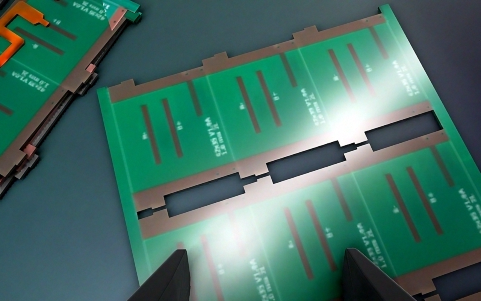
Compared with the jaws, the spot at pixel (105, 195) is off to the left.
Right now, the green panel located at (112, 7) is 11.1 centimetres from the gripper tips.
Comparing distances from the fingertips to the spot at pixel (440, 134) and to the green circuit board panel located at (174, 132), the shorter one belongs to the green circuit board panel located at (174, 132).
Aiming the tool tip at the spot at pixel (454, 25) without moving forward requires 7.3 centimetres right and 5.7 centimetres up.
